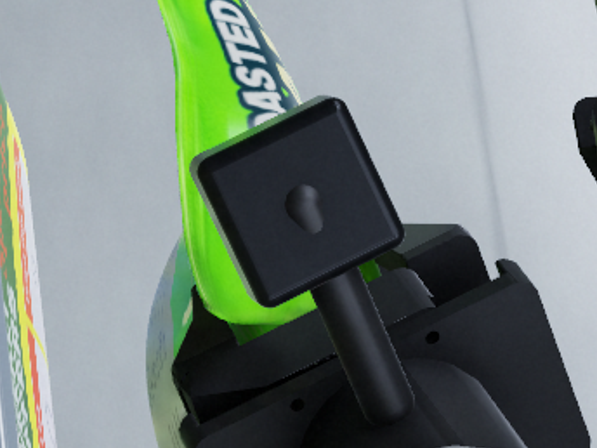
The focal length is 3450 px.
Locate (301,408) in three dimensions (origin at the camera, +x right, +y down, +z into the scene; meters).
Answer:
(0.001, 0.049, 0.911)

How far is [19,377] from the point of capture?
2.485 feet

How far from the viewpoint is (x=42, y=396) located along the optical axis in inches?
30.85

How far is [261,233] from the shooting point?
86.6 centimetres

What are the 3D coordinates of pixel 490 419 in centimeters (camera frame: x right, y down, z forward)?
(5.0, 5.1, 89.7)

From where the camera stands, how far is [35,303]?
31.39 inches

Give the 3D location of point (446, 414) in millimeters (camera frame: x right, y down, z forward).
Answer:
(38, 49, 892)

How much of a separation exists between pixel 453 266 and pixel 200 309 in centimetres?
7.8

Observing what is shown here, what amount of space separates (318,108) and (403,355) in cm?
8.2

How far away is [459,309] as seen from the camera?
913 mm

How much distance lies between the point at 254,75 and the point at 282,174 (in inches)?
4.48

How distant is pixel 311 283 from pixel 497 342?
74mm

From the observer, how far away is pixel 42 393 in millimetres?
785

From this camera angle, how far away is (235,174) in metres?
0.864

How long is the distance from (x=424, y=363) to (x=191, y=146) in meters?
0.091

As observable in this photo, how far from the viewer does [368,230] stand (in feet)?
2.855

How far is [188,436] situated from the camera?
0.910 meters

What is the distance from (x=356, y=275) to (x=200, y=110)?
0.324ft
